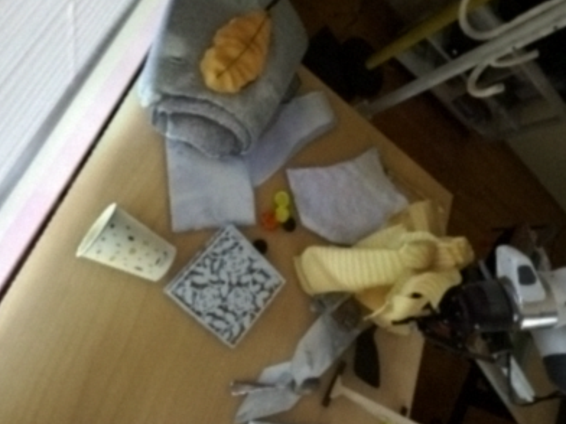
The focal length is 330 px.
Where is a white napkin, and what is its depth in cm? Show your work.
Location: (227, 192)
Endpoints: (168, 184), (251, 178)
Apparent size = sqrt((251 - 168)^2 + (184 - 178)^2) = 83 px
Real size ≈ 15.4 cm
Distance = focal length * real size / apparent size = 330 * 15.4 / 83 = 61.2 cm
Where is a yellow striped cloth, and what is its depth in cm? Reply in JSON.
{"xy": [422, 245], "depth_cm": 54.7}
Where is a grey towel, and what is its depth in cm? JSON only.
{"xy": [231, 121], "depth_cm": 55.3}
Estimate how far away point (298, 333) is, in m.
0.678
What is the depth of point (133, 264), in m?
0.462
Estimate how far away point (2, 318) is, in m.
0.426
